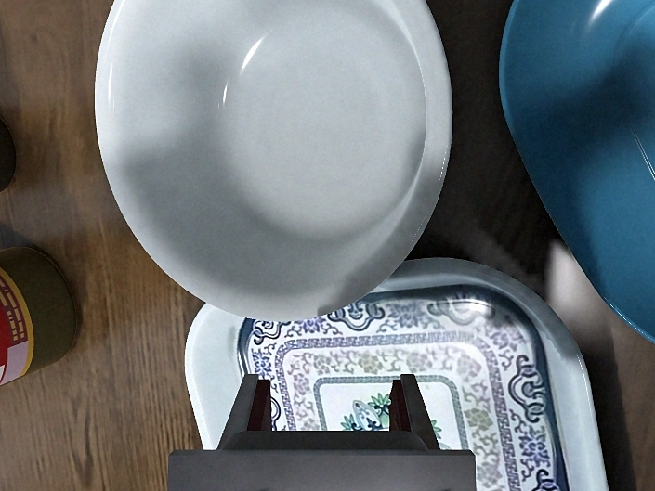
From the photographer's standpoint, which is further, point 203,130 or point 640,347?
point 203,130

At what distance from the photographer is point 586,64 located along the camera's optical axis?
0.557 ft

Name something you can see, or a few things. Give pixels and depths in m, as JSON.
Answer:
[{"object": "small white bowl", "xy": [223, 147], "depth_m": 0.225}]

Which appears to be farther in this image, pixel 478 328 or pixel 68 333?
pixel 68 333

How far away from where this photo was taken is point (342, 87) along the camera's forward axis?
20.4 cm

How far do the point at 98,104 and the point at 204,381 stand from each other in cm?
11.3

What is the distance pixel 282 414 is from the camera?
247 mm

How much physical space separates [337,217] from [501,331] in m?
0.07

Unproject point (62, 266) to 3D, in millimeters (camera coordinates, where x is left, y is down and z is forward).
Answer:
(130, 10, 297)

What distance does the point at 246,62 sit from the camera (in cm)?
21.6

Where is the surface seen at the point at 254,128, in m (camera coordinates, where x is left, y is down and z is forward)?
(0.027, -0.043, 0.222)

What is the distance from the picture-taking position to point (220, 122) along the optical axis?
8.81 inches

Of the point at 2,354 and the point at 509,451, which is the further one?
the point at 2,354

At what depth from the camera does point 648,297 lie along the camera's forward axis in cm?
16.6

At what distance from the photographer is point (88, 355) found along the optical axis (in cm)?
30.2

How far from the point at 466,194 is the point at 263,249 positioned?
0.07m

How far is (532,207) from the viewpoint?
0.19 metres

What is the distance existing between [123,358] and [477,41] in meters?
0.21
